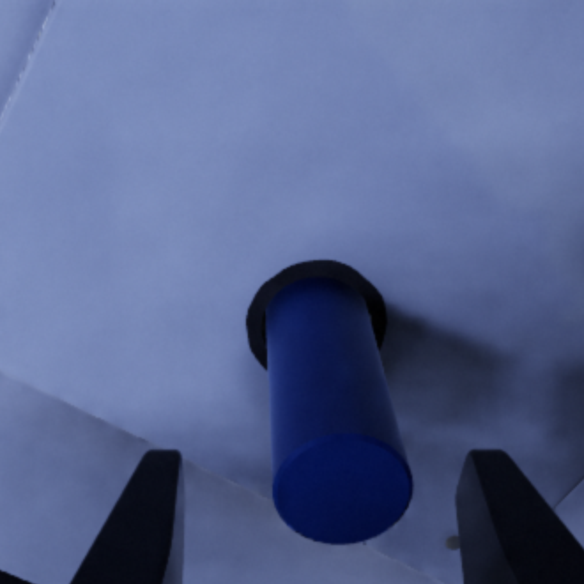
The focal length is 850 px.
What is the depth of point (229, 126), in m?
0.12
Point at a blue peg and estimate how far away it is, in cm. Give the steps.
Pixel: (328, 365)
Edges: (270, 425), (390, 395)
Span in the image = sqrt((390 - 270)^2 + (425 - 395)^2) = 124 px
Actual span: about 1.5 cm
Depth = focal length * actual span / span in the image = 850 * 1.5 / 124 = 10.3 cm
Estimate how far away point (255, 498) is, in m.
0.16
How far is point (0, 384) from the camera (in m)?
0.15
